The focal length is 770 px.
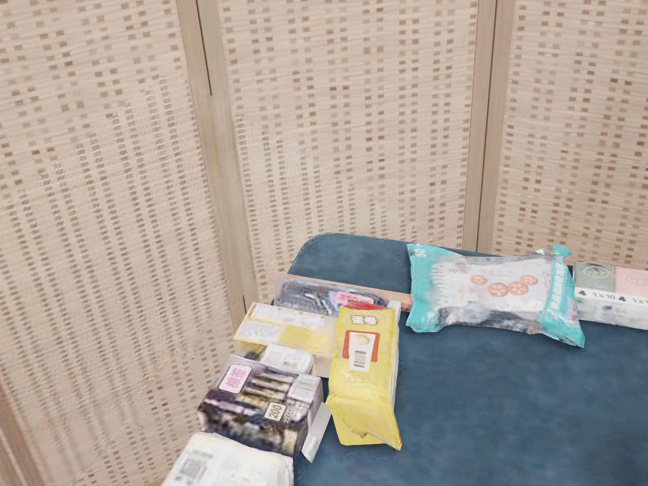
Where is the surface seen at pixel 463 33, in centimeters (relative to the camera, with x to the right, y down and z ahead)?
(23.9, -35.9, 131.3)

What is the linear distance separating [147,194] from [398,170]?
465 millimetres

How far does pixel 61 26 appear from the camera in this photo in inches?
44.04

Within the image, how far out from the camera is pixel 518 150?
1.435 meters

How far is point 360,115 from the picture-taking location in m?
1.365

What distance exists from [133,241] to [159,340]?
24.6 centimetres

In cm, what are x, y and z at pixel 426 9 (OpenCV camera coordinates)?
(16.9, -38.8, 127.4)

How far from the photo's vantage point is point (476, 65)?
4.434ft

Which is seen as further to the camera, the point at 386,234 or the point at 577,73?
the point at 386,234

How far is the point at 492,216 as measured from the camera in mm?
1541

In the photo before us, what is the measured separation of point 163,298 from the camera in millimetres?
1465

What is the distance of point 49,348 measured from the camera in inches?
55.52

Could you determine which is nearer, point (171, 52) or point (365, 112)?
point (171, 52)

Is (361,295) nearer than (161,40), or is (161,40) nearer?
(361,295)

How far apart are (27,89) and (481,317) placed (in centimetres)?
74.1

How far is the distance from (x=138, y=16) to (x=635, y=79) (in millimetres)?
807

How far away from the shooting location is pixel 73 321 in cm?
140.3
